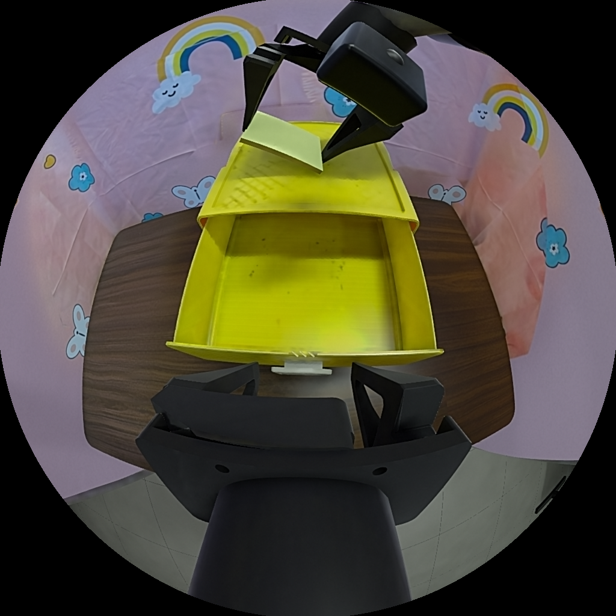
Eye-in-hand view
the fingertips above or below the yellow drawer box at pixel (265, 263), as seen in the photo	below
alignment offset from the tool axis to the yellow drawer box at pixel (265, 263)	left: 2 inches, then up: 3 inches
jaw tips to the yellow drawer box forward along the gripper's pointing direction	3 inches
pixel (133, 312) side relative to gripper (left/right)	left
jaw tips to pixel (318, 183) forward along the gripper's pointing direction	2 inches
